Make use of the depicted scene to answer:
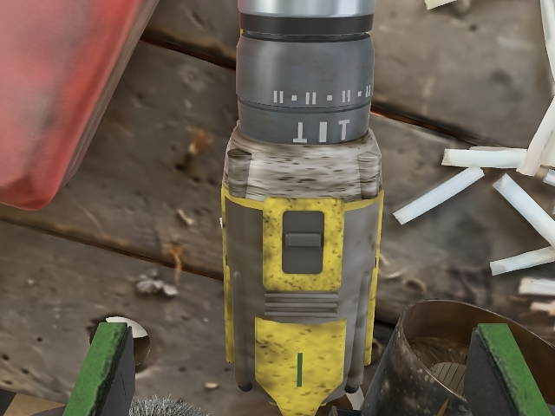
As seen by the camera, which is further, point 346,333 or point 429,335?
point 429,335

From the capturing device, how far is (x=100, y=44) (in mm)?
318

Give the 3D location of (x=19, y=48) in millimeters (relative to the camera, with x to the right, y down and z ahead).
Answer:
(-128, -79, 306)

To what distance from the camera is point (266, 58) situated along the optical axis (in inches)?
6.96

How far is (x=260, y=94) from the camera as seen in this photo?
0.596 feet

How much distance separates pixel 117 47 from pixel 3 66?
5.7 centimetres

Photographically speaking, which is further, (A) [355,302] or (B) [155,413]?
(B) [155,413]

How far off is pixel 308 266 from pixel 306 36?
0.070 metres

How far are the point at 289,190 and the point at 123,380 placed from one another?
0.237ft

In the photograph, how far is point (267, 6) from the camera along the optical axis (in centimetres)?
17.2

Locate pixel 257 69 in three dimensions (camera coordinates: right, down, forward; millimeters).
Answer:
(-6, -40, 180)

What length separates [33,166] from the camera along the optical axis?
0.334 metres

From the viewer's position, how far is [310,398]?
0.703ft

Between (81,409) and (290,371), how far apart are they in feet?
0.309

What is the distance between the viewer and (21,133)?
32.3cm

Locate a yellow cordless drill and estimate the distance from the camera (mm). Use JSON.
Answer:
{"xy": [319, 140], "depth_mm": 183}

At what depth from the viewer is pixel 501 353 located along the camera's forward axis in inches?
5.70

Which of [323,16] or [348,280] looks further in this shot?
[348,280]

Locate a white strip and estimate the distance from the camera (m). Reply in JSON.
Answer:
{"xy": [525, 200], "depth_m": 0.426}
